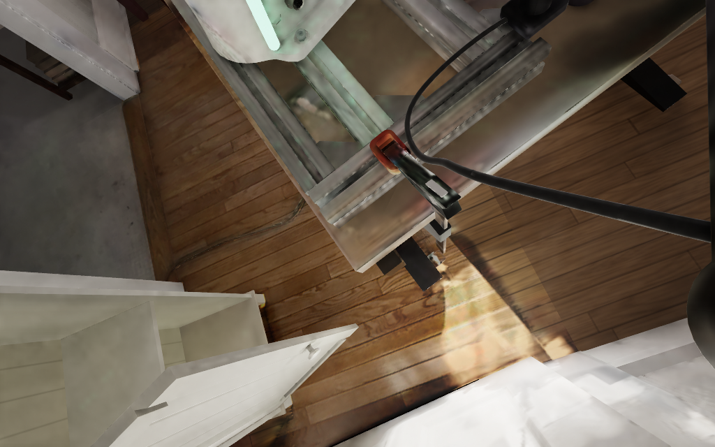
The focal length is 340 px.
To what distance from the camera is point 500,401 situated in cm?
76.4

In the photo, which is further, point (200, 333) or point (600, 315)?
point (200, 333)

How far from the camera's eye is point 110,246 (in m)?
1.43

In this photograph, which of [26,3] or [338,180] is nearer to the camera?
[338,180]

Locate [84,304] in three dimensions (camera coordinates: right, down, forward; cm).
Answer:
(-52.0, 15.3, 65.0)

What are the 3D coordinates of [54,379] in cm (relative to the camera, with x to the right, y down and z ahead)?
(-68.0, 35.0, 76.6)

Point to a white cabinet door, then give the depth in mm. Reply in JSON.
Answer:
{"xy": [246, 386], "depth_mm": 588}

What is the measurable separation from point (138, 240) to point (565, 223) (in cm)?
156.6

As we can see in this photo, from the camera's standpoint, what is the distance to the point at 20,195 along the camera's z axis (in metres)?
1.64

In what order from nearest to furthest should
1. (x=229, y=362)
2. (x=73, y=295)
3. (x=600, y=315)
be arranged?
1. (x=229, y=362)
2. (x=73, y=295)
3. (x=600, y=315)

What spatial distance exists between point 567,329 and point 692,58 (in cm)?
88.4

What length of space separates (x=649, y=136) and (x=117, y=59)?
2.06 metres

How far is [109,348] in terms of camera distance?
0.77m

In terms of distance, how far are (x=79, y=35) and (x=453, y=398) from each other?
6.206 feet

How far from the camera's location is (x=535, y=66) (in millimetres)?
328

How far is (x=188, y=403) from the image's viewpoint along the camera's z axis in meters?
0.43

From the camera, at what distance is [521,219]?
1.04 meters

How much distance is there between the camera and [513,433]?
0.59 m
